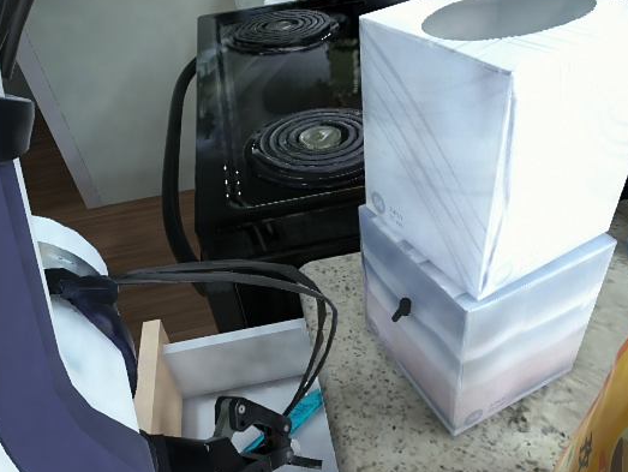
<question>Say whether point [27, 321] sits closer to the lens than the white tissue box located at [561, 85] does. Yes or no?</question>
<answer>yes</answer>
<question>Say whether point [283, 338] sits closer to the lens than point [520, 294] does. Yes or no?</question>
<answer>no</answer>
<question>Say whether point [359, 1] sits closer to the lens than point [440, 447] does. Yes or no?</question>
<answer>no</answer>
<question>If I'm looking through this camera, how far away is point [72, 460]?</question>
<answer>0.127 m</answer>
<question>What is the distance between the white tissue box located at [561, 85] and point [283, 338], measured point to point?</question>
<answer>0.374 m</answer>
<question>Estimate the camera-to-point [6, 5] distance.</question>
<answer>0.119 m</answer>
